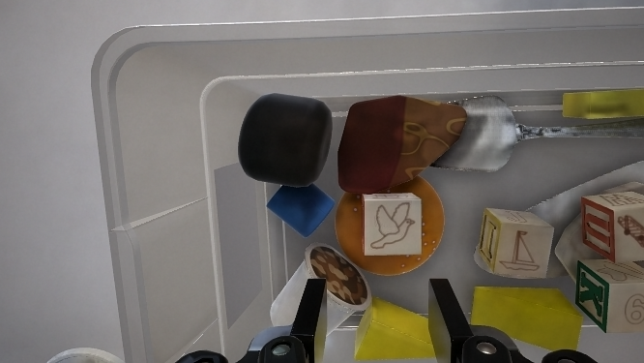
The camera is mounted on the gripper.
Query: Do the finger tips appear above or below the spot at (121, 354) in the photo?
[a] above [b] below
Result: [a]
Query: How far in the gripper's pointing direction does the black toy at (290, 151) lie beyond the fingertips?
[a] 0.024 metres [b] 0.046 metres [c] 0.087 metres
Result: [b]
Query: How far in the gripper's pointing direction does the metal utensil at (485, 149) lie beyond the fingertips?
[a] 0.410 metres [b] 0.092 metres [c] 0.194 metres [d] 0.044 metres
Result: [b]
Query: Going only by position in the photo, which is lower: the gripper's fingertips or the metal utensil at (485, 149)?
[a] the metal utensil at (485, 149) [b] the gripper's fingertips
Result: [b]
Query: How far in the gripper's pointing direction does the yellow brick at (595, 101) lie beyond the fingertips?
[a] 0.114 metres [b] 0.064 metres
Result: [b]
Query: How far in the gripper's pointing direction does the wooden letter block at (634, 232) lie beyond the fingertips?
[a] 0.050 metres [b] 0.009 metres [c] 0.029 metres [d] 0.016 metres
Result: [a]
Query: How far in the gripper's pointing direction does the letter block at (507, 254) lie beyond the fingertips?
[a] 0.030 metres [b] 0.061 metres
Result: [b]
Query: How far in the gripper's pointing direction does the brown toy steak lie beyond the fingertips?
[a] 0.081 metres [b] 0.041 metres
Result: [a]
